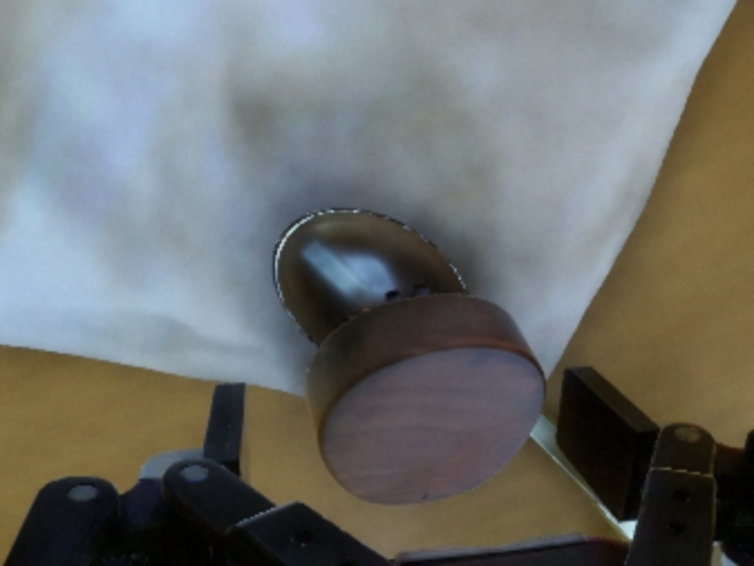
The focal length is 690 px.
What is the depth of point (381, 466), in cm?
16.6
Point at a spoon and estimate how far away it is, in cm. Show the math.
Pixel: (321, 283)
Opposite edges: (277, 293), (429, 239)
Apparent size = sqrt((429 - 277)^2 + (293 - 239)^2) = 161 px
True size ≈ 3.5 cm
Depth = focal length * true size / apparent size = 690 * 3.5 / 161 = 15.0 cm
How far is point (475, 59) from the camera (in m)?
0.138
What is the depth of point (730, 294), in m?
0.175
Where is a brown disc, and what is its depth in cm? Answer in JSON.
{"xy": [399, 419], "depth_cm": 15.1}
